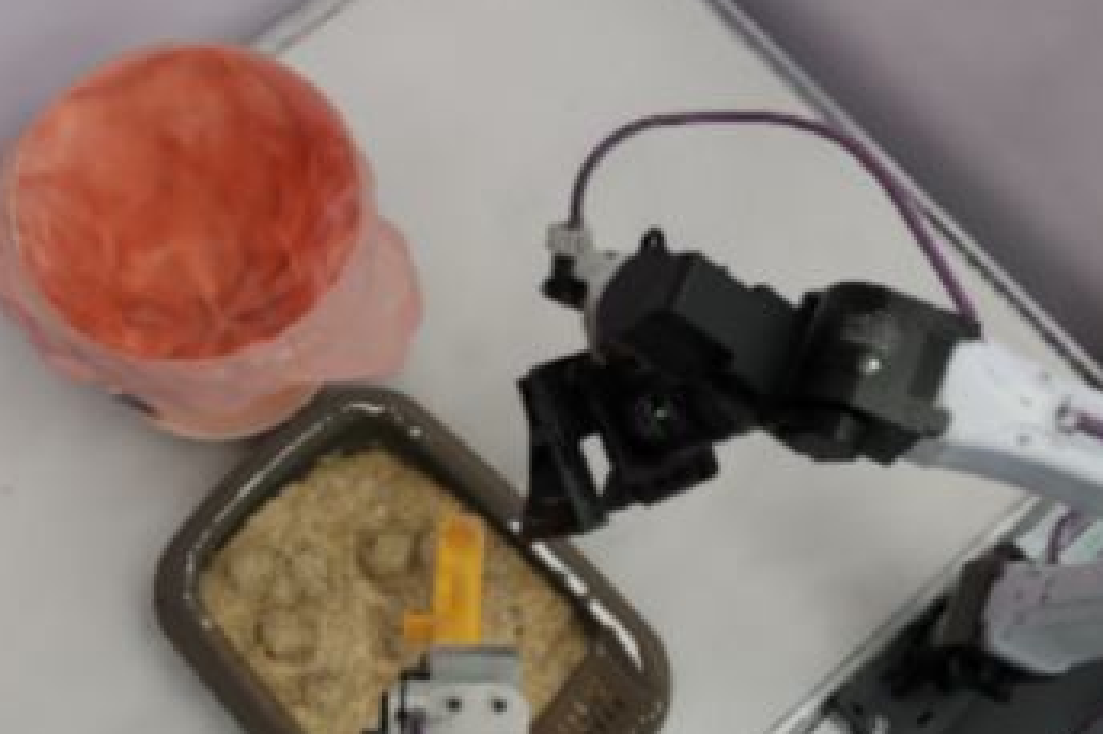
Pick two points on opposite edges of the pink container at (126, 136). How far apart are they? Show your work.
True size: about 26.6 cm
Edges: (144, 45), (236, 412)
Size in the image = sqrt((236 - 144)^2 + (412 - 45)^2) = 378 px
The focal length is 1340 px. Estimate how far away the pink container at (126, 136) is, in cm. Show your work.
Depth = focal length * true size / size in the image = 1340 * 26.6 / 378 = 94.3 cm
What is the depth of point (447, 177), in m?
1.17
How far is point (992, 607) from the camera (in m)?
0.90
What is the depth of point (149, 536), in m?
1.07
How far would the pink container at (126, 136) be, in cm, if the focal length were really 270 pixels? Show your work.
Depth = focal length * true size / size in the image = 270 * 26.6 / 378 = 19.0 cm
